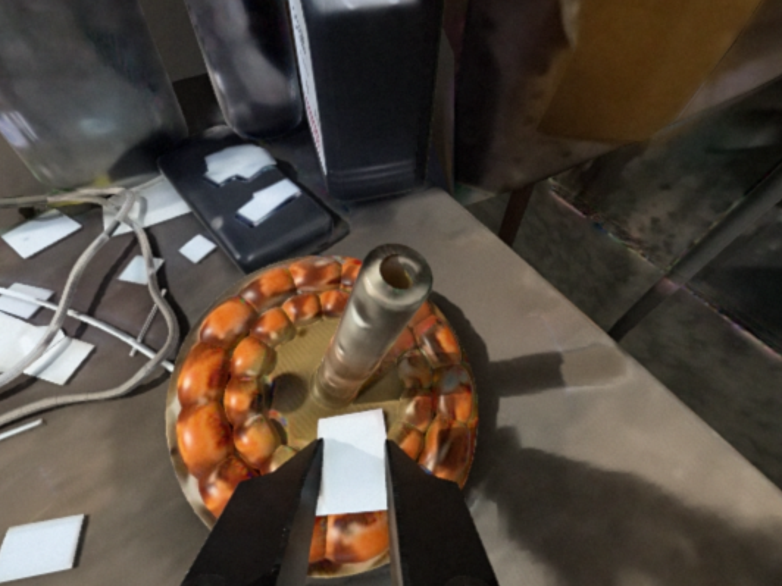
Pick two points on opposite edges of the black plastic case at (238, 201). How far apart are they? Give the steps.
True span ≈ 6.7 cm
Edges: (206, 229), (278, 170)
Span in the image = √((278 - 206)² + (229 - 170)²) = 93 px
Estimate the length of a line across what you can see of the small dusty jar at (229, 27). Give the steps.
True span ≈ 6.6 cm
Edges: (196, 36), (286, 14)
Span in the image = √((286 - 196)² + (36 - 14)²) = 93 px
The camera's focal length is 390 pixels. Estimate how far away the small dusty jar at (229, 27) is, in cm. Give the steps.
Distance = focal length × true span / span in the image = 390 × 6.6 / 93 = 27.7 cm
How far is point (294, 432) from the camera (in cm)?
15.4
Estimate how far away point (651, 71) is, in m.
0.36
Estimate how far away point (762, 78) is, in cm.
55.2
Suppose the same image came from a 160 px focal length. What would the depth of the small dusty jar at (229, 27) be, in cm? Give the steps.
Distance = focal length × true span / span in the image = 160 × 6.6 / 93 = 11.4 cm
